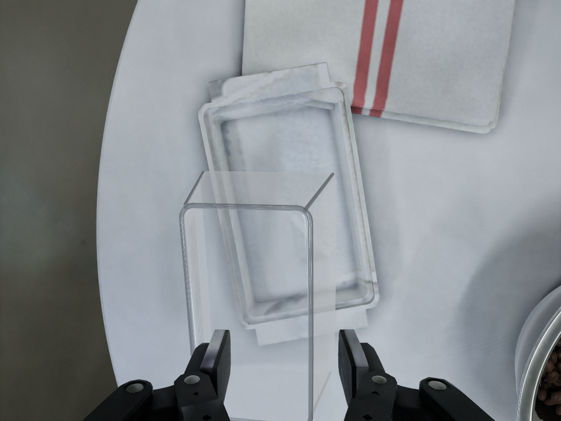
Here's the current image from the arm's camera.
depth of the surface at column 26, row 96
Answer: I'd say 98.1 centimeters.
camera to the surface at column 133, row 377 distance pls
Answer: The depth is 30.6 centimeters.
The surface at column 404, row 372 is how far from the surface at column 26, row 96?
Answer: roughly 104.7 centimeters
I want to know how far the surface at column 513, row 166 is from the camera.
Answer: Depth: 29.4 centimeters.
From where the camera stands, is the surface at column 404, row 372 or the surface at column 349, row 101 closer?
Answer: Pretty sure it's the surface at column 349, row 101.
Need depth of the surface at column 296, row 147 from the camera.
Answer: Estimated at 28.6 centimeters.
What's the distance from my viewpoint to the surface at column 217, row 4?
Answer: 27.6 centimeters, roughly.
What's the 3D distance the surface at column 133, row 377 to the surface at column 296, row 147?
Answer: roughly 20.9 centimeters
